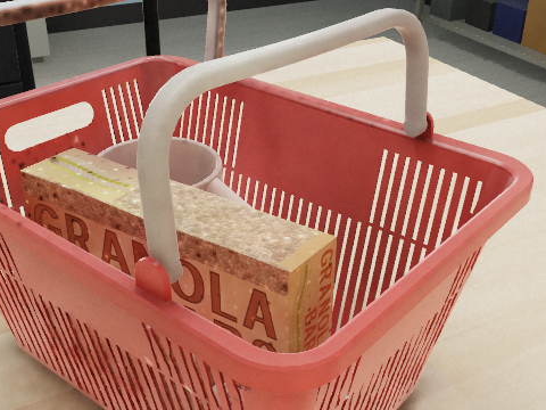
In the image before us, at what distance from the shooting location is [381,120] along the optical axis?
16.37 inches

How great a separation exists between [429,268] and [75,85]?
27.1cm

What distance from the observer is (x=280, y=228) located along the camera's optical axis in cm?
33.5

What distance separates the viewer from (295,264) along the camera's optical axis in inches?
12.23

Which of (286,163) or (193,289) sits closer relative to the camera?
(193,289)

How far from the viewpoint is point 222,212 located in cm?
34.7

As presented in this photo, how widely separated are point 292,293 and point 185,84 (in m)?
0.105

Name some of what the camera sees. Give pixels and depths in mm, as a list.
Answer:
- red basket (319, 148): 440 mm

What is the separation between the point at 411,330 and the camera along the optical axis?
13.38 inches

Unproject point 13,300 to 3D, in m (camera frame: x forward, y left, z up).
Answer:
(0.404, 0.140, -0.051)

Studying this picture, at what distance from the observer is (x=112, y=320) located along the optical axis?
1.055ft

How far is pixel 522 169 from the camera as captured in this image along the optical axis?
14.37 inches

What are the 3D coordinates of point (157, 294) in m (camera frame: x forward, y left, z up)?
(0.269, 0.042, -0.032)

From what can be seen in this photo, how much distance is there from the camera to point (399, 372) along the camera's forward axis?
0.367m

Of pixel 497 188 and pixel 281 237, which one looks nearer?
pixel 281 237

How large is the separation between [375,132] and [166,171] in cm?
18.7

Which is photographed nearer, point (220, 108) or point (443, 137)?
point (443, 137)
